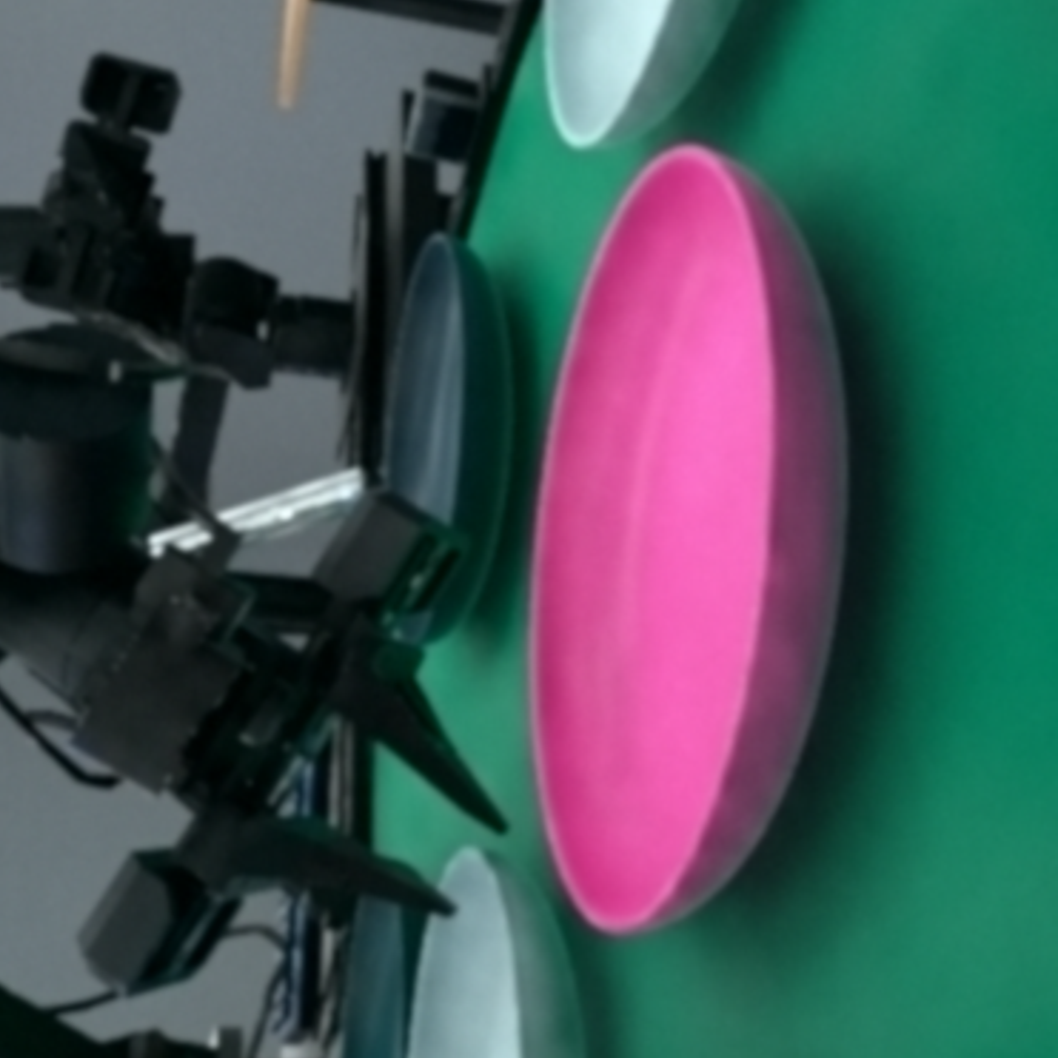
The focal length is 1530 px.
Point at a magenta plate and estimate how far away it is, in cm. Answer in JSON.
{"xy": [728, 500], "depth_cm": 40.0}
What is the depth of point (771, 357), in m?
0.307
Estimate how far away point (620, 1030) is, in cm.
46.4
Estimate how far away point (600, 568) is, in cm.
47.9
